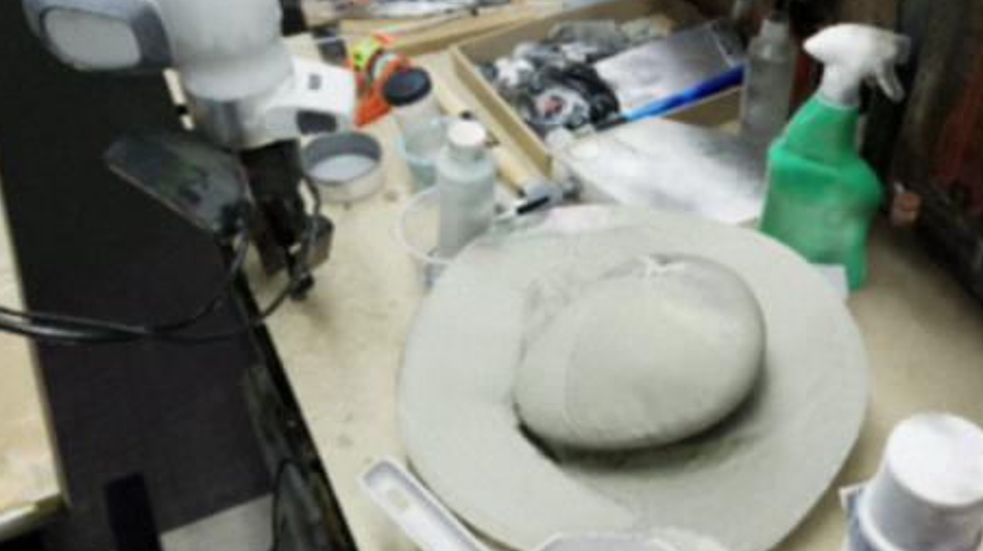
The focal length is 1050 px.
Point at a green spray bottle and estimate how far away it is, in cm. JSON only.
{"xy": [838, 192], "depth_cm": 94.0}
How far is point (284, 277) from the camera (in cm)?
102.1
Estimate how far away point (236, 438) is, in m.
2.043
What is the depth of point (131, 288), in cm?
232.5
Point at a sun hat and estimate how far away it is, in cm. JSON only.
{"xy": [537, 364], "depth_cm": 83.7}
